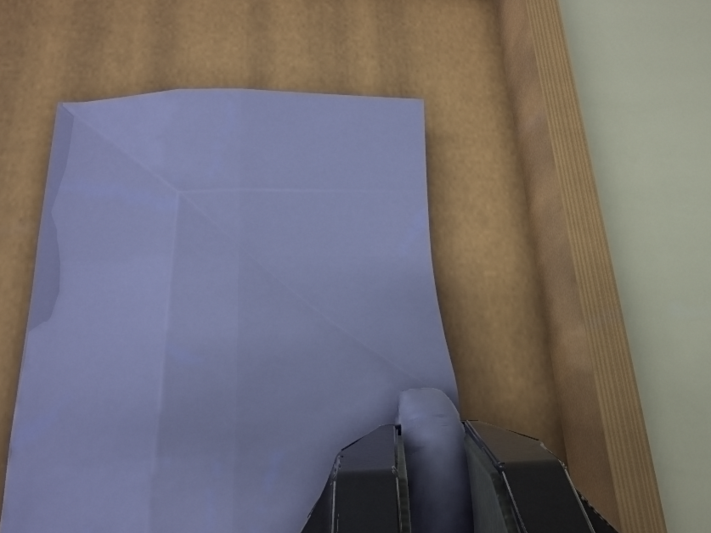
- camera-to-wooden tray wall near column 601, row 403 distance: 12.0 centimetres.
- camera-to-spot at column 313, row 244 distance: 13.3 centimetres.
- camera-to-spot at column 624, row 176 distance: 17.2 centimetres.
- camera-to-spot at column 493, row 91 distance: 16.8 centimetres.
